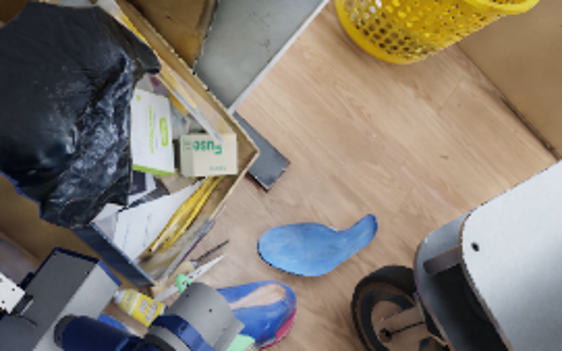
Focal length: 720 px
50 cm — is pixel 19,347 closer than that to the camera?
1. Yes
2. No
2
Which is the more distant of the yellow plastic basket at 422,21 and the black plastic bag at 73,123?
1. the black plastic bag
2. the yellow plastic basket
2
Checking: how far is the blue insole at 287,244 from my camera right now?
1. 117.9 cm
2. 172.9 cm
1
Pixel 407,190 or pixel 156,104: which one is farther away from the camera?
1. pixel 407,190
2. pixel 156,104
1
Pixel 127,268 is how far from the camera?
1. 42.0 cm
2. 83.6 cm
2
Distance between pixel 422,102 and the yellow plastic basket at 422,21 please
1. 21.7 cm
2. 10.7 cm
1
